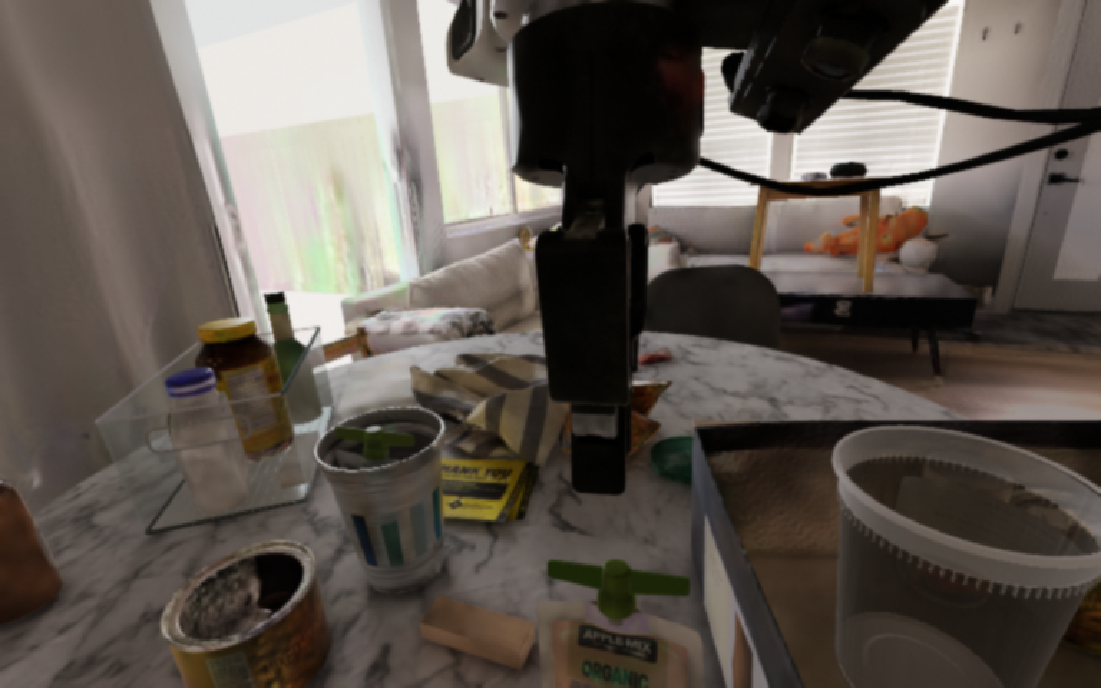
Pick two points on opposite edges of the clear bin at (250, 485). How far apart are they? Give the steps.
Physical span ≈ 25.6 cm
Edges: (109, 452), (333, 404)
Span in the image = sqrt((333 - 109)^2 + (452 - 404)^2) = 229 px
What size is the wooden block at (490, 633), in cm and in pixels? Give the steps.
Physical span ≈ 7.8 cm
Edges: (425, 613), (531, 647)
Span in the image = sqrt((531 - 425)^2 + (647 - 613)^2) = 111 px
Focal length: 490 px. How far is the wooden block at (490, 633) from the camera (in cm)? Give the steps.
Depth = focal length * physical span / span in the image = 490 * 7.8 / 111 = 34.4 cm
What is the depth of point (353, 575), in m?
0.403
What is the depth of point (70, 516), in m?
0.506
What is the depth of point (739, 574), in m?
0.250
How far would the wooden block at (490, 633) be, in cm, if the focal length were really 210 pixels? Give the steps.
Depth = focal length * physical span / span in the image = 210 * 7.8 / 111 = 14.8 cm
